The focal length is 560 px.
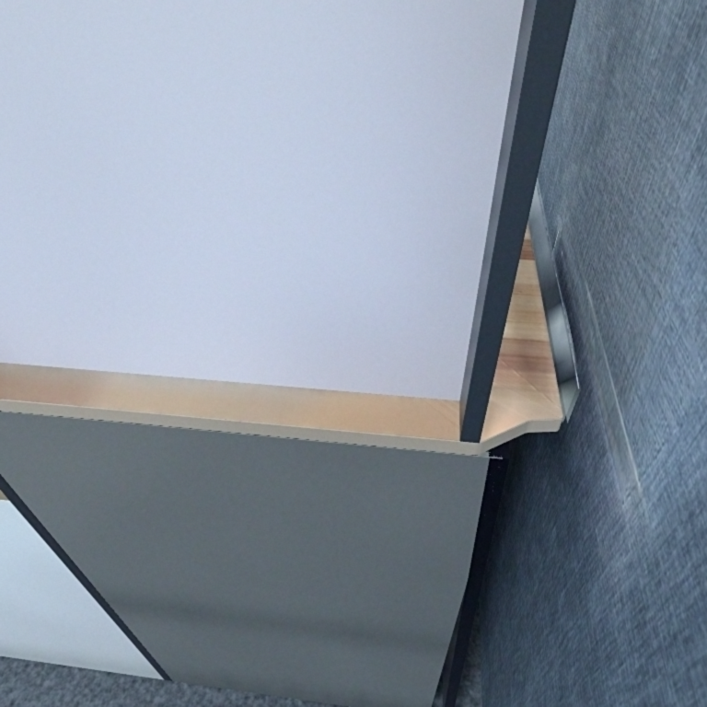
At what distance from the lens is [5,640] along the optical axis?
2.402ft

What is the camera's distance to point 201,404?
0.336 metres

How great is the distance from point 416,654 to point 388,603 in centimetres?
12.4

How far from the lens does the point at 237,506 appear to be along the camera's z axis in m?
0.398

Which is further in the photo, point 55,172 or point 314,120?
point 55,172

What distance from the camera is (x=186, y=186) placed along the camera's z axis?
25.5 cm

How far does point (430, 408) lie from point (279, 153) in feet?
0.553

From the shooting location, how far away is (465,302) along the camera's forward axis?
0.280 meters

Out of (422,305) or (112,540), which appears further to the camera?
(112,540)

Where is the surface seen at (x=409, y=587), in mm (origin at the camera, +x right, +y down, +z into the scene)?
(46, 192, 456)

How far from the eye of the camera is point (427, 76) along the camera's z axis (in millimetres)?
208

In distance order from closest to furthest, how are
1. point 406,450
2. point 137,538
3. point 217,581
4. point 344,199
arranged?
point 344,199
point 406,450
point 137,538
point 217,581

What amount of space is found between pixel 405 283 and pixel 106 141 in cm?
15.0

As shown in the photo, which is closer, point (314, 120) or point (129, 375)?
point (314, 120)

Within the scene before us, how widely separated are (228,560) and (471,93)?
40.0 centimetres

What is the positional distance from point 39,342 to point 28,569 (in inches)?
12.34

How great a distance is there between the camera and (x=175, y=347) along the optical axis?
33.2 centimetres

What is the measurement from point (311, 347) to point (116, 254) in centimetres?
11.4

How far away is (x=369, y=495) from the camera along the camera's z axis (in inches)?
14.34

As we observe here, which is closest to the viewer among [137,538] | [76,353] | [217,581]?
[76,353]

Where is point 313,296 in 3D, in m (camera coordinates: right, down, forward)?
(-0.021, -0.030, 0.291)

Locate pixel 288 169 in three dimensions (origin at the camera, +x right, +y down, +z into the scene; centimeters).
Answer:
(-2.8, -8.0, 24.2)

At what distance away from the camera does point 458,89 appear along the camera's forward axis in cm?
21.0
